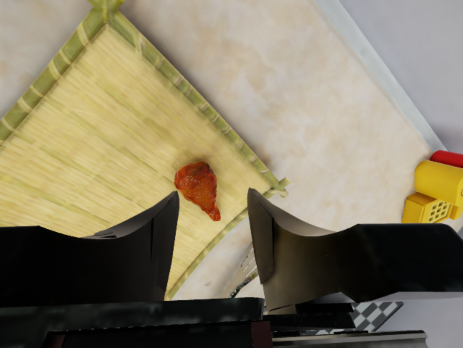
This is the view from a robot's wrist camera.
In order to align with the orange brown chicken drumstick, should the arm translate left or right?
left

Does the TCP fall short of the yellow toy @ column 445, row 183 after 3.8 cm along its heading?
Yes.

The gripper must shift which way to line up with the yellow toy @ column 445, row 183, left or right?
right

